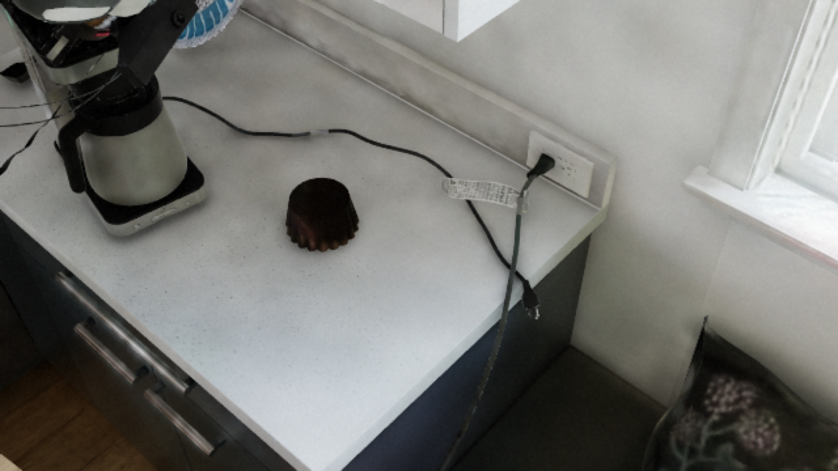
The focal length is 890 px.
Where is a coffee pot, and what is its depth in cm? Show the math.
Location: (128, 172)
Edges: (61, 156), (177, 134)
Apparent span = √((177 - 61)² + (156 - 134)²) = 118 px
Physical span ≈ 17.8 cm
Depth = focal length · physical span / apparent span = 890 · 17.8 / 118 = 134.3 cm
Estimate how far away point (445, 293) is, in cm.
133.1
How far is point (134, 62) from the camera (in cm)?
107.0
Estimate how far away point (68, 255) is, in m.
1.392
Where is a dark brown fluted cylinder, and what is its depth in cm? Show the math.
Location: (322, 213)
Edges: (322, 177), (322, 252)
Apparent span = 252 - 177 = 75 px
Physical span ≈ 12.1 cm
Depth = focal length · physical span / apparent span = 890 · 12.1 / 75 = 143.6 cm
